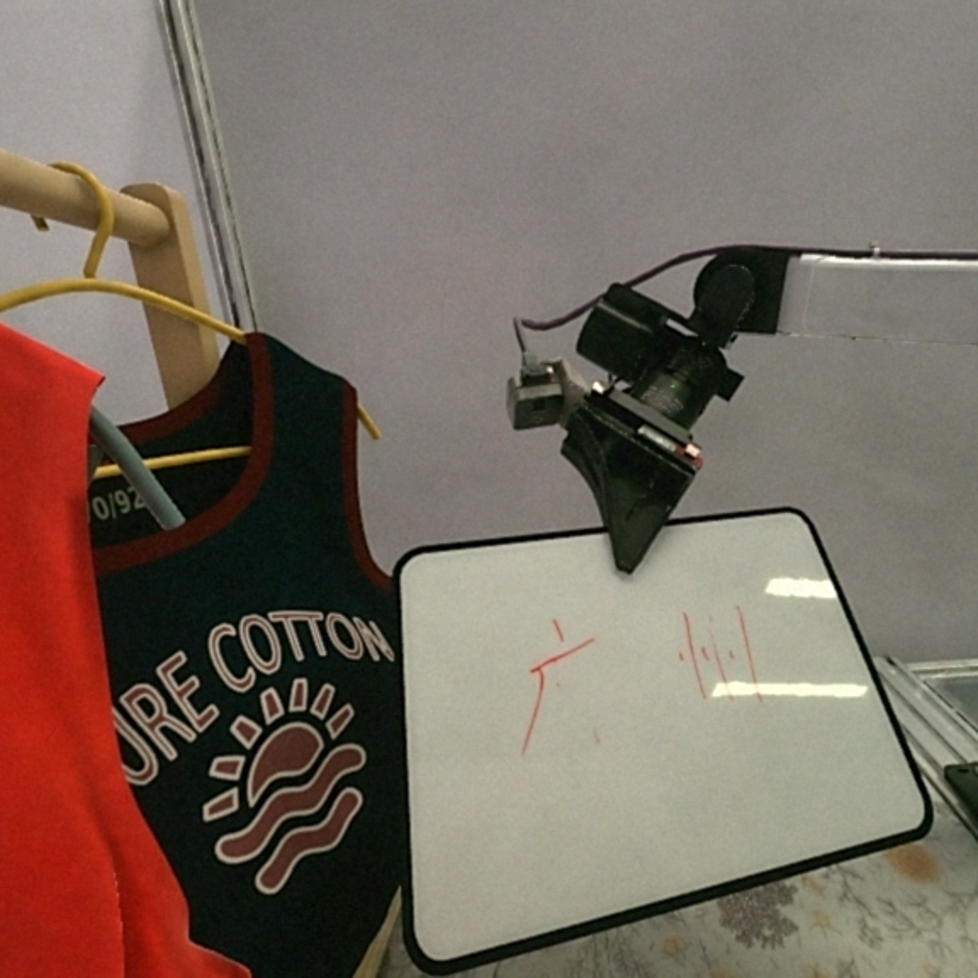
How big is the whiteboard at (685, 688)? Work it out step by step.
True span ~ 30.1 cm
Endpoints: (397, 771), (863, 638)
Span in pixels = sqrt((863 - 397)**2 + (771 - 638)**2) = 485 px
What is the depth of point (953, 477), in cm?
68.8
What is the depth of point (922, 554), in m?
0.712
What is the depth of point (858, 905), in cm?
42.0
